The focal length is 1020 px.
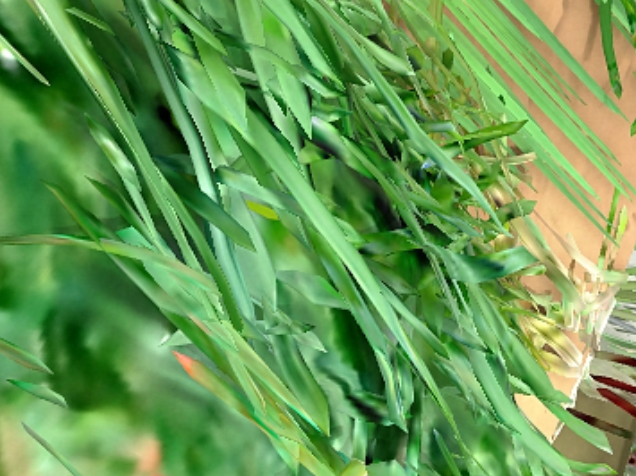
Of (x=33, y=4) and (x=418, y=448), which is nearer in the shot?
(x=33, y=4)

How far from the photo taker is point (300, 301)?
312 mm

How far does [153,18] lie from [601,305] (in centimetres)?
33.3

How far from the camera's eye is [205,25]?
271mm

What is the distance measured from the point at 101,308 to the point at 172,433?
0.144ft

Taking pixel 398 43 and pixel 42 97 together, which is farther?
pixel 398 43

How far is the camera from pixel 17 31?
25.1 cm

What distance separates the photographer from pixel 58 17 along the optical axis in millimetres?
242

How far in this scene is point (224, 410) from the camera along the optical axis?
30.0 centimetres

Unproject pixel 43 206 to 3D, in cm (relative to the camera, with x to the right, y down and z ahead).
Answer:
(-7.2, -0.8, 26.5)

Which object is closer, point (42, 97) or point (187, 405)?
point (42, 97)

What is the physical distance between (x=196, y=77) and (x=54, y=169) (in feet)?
0.144

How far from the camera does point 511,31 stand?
0.478 metres

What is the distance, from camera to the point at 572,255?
0.514 metres

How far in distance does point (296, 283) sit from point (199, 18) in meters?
0.084

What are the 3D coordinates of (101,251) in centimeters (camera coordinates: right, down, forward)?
(-5.9, 0.4, 27.6)

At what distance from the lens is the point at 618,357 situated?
0.938 metres
